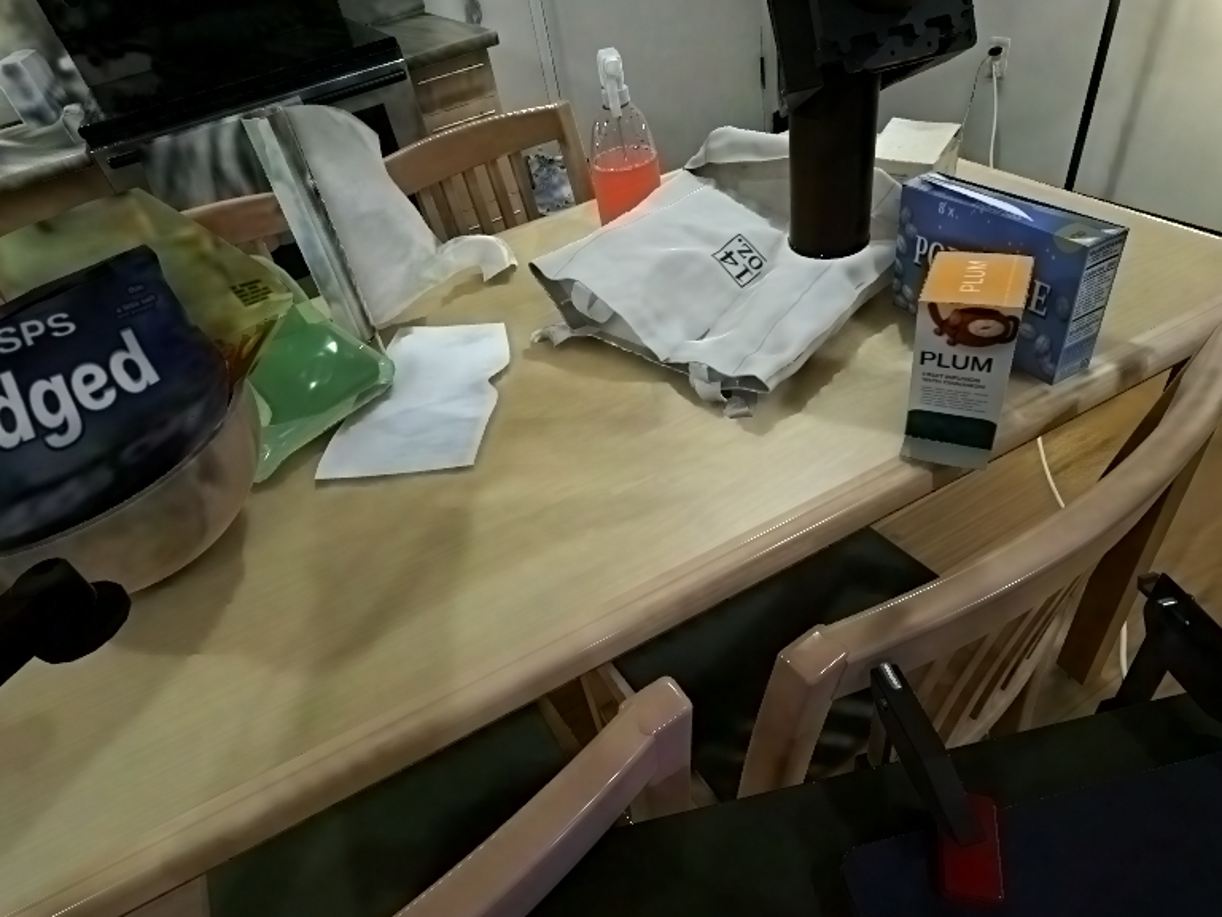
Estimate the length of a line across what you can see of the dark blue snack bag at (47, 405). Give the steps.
Physical span ≈ 15.5 cm
Opposite edges: (0, 305), (99, 514)
Span in the image = sqrt((99 - 0)^2 + (514 - 305)^2) = 231 px
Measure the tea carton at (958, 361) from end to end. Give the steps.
Physical span ≈ 17.4 cm
Opposite edges: (936, 463), (983, 251)
Span in the image = sqrt((983 - 936)^2 + (463 - 251)^2) = 217 px
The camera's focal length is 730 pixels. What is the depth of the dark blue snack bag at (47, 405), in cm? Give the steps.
Depth = focal length * physical span / span in the image = 730 * 15.5 / 231 = 49.0 cm
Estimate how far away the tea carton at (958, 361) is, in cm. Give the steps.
Depth = focal length * physical span / span in the image = 730 * 17.4 / 217 = 58.5 cm
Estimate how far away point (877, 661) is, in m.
0.389
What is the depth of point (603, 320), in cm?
83.2
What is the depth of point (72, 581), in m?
0.347
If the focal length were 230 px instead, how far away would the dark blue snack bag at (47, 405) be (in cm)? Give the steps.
Depth = focal length * physical span / span in the image = 230 * 15.5 / 231 = 15.4 cm
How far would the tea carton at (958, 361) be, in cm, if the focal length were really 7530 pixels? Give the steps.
Depth = focal length * physical span / span in the image = 7530 * 17.4 / 217 = 603.8 cm
